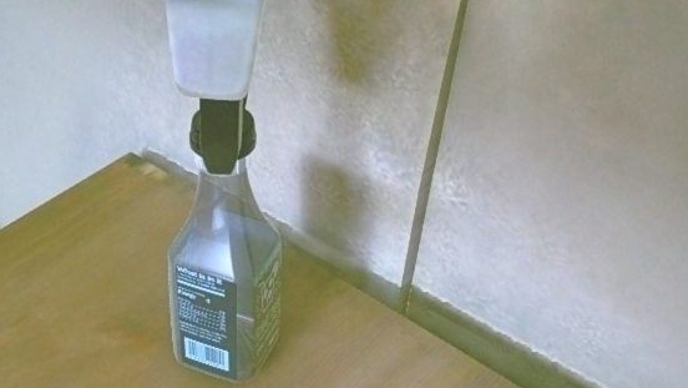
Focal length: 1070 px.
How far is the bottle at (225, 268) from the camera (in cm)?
75.5
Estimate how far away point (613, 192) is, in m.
0.703
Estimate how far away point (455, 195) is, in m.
0.791
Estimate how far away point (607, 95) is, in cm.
66.8
